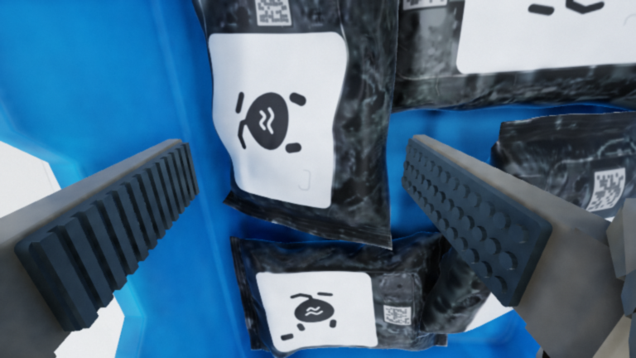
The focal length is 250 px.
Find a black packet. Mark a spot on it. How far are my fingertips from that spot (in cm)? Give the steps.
Where the fingertips would meet: pixel (300, 153), depth ≈ 10.2 cm
Black packet: pixel (330, 118), depth ≈ 9.2 cm
Forward = object depth - fingertip depth = 9.2 - 10.2 = -1.0 cm
Right of the fingertips ≈ 1.2 cm
Down from the fingertips ≈ -1.2 cm
Total distance = sqrt(forward^2 + right^2 + down^2) = sqrt((-1.0)^2 + 1.2^2 + (-1.2)^2) = 2.0 cm
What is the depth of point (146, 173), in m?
0.06
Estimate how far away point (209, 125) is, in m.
0.12
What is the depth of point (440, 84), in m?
0.10
